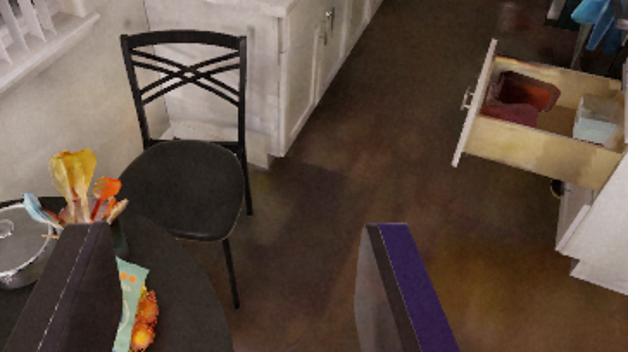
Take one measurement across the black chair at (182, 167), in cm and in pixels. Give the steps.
Actual size ≈ 47.9 cm
Edge pixels: (127, 166), (248, 170)
Size in pixels = √((248 - 127)² + (170 - 166)²) = 121 px
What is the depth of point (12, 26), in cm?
162.6
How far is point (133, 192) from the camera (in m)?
1.76
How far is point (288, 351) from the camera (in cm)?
181.4
